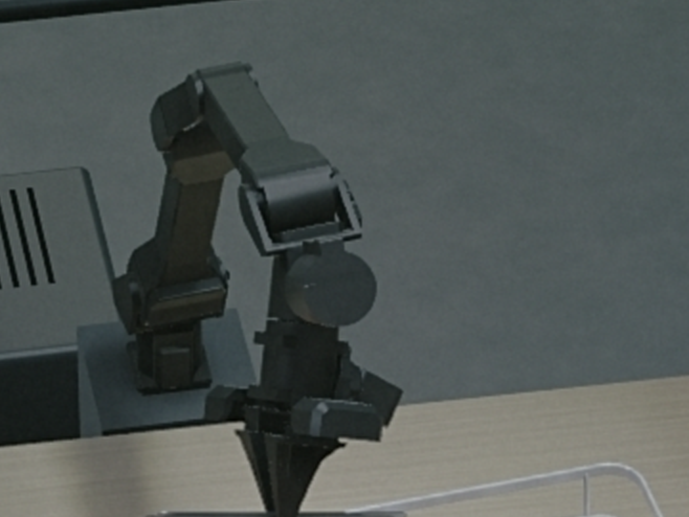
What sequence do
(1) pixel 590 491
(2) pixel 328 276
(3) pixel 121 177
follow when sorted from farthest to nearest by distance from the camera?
(3) pixel 121 177, (1) pixel 590 491, (2) pixel 328 276

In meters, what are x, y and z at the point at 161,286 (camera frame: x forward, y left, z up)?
(4.834, 0.152, -0.023)

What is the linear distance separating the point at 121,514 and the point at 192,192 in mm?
291

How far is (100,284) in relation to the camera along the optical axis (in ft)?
17.040

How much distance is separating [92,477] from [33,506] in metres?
0.060

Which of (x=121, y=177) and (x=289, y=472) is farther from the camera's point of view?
(x=121, y=177)

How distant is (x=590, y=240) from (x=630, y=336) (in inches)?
6.53

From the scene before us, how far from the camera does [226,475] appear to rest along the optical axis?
15.934ft

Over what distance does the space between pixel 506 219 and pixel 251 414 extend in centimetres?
188.9

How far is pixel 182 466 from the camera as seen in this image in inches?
191.57

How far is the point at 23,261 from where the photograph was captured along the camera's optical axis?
5.218 metres

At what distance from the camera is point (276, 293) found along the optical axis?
4.412 metres

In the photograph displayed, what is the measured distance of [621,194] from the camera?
634.4 cm

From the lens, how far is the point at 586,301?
20.342 ft

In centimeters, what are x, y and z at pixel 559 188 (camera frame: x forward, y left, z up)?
(635.1, -23.6, 7.7)

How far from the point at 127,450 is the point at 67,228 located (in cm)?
42.4

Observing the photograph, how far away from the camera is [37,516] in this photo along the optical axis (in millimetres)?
4816

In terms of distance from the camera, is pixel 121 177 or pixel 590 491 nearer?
pixel 590 491

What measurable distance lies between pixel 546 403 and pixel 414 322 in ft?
4.085

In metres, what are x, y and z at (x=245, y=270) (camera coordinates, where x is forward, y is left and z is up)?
(6.237, 0.106, -0.013)

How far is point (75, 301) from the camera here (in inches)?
203.73

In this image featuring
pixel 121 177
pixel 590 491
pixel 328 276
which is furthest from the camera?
pixel 121 177
